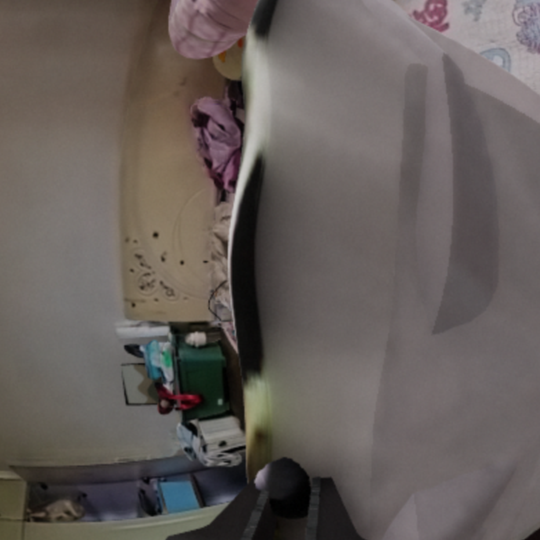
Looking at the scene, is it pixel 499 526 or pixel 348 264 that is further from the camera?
pixel 499 526

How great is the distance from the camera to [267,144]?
2.27 inches

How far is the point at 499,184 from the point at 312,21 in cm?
5.8

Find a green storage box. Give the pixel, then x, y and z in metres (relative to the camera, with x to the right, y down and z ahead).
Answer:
[196, 368], at (-0.394, 0.515, 1.766)

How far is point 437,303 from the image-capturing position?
0.066 metres

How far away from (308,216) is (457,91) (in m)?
0.045

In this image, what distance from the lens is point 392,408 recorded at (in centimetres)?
6.5

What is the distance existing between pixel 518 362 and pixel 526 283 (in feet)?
0.078

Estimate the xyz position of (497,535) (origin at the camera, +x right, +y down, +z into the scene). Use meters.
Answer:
(0.085, 0.116, 0.093)

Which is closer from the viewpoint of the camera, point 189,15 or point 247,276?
point 247,276

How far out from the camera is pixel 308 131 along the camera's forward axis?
0.189 ft

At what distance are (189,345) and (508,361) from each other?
1880mm

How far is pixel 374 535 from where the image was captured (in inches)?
2.67

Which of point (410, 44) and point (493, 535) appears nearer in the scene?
point (410, 44)

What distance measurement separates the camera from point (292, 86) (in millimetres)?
57

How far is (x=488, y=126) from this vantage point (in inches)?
2.63

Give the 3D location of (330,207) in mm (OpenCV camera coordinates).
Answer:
(11, -11, 60)

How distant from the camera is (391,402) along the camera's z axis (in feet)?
0.212
